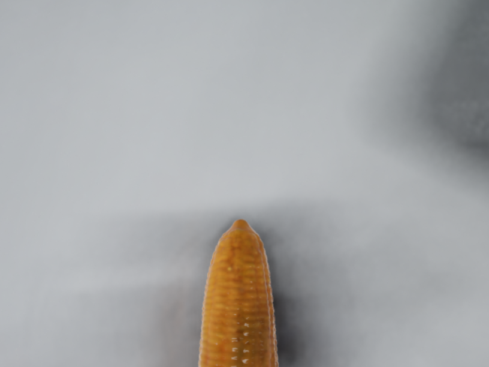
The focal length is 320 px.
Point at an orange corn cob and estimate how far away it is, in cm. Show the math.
Position in the image: (244, 280)
Opposite edges: (201, 331), (275, 331)
Size in the image = 275 - 201 = 74 px
Physical size ≈ 4.4 cm
Distance from the camera = focal length × physical size / size in the image = 320 × 4.4 / 74 = 19.0 cm
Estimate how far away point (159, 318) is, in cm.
22.2
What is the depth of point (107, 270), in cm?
22.8
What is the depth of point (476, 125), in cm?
24.5
